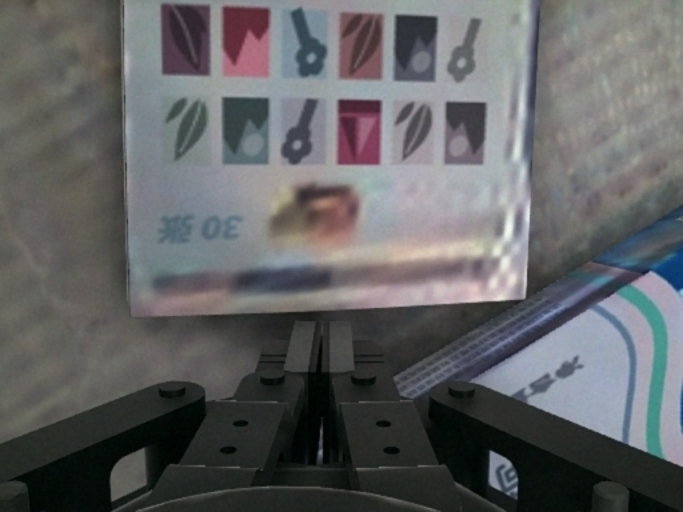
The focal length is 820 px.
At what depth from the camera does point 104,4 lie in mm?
192

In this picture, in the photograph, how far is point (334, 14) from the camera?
18.7cm

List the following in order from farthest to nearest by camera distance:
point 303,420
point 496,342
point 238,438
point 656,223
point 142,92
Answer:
point 656,223, point 496,342, point 142,92, point 303,420, point 238,438

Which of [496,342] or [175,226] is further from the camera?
[496,342]

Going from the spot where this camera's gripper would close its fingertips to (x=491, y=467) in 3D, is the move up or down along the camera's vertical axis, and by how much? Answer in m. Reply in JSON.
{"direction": "down", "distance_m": 0.024}

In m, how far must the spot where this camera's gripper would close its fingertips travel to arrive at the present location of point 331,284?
0.020

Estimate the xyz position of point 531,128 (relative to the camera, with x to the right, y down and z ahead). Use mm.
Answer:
(47, -31, 202)

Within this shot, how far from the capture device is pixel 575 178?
226 millimetres

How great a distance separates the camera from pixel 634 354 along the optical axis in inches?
7.94

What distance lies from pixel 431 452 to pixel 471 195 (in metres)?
0.096

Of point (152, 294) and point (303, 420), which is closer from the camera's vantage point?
point (303, 420)

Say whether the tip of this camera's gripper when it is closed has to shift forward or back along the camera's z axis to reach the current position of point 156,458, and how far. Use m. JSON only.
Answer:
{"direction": "back", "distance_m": 0.047}

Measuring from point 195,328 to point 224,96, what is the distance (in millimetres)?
61

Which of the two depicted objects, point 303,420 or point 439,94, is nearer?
point 303,420

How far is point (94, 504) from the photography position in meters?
0.134

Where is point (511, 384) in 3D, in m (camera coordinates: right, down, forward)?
(0.041, 0.031, 0.198)

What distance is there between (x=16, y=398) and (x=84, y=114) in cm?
7.1

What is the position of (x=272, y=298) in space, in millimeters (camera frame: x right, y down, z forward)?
(-16, 10, 194)

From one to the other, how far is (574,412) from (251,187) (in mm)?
95

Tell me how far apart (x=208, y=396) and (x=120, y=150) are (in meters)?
0.066

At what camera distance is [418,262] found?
0.201m

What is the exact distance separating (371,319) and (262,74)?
0.236ft

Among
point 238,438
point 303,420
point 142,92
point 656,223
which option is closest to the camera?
point 238,438

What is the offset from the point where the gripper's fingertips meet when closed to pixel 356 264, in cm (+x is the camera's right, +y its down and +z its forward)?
(0.8, -2.5, 0.1)

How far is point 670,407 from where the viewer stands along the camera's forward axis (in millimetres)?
205

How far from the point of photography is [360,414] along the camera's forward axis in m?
0.131

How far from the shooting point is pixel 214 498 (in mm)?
67
